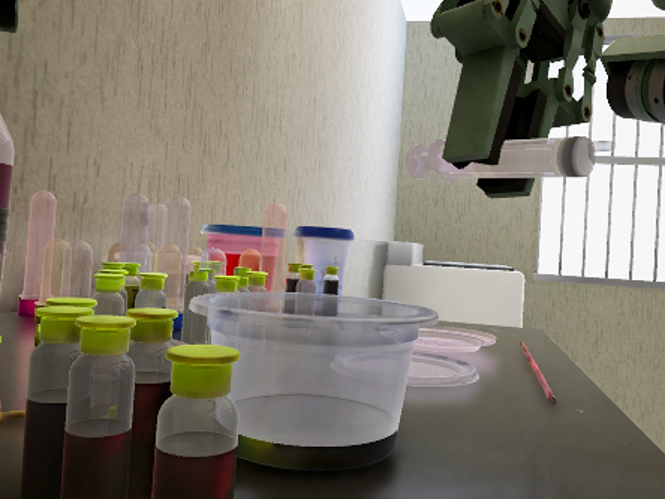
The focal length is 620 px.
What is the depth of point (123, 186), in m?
0.80
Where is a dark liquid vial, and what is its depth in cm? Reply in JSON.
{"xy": [190, 412], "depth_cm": 13.2}
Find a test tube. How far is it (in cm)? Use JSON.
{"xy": [80, 261], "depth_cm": 51.2}
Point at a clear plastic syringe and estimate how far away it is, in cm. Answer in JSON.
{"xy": [545, 155], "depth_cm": 25.2}
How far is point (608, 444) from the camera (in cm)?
28.7
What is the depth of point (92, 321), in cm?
17.3
